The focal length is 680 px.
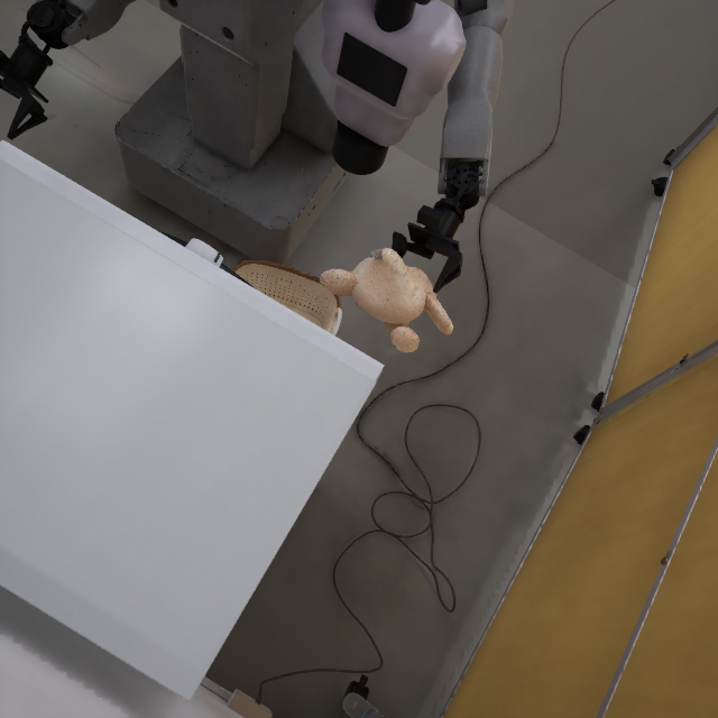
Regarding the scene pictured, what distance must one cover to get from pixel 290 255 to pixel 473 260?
0.549 m

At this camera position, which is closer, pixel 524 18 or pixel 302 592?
pixel 302 592

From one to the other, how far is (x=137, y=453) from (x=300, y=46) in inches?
45.12

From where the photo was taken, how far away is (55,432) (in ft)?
2.579

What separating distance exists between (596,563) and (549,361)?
0.795 metres

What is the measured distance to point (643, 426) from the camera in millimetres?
1429

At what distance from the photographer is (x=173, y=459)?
799mm

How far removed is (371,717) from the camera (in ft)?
4.718

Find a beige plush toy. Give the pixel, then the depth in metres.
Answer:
(381, 297), 1.151 metres

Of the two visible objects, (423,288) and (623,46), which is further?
(623,46)

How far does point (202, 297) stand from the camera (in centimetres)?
87.9

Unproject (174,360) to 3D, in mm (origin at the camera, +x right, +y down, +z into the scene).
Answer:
(-228, 2, 842)

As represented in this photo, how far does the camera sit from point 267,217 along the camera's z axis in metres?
1.641

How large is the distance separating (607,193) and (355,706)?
166.5cm

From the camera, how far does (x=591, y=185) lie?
7.132ft

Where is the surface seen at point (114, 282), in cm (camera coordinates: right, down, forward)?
(-31.0, -9.8, 86.5)

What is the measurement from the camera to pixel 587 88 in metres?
2.324

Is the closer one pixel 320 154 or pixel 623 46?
pixel 320 154
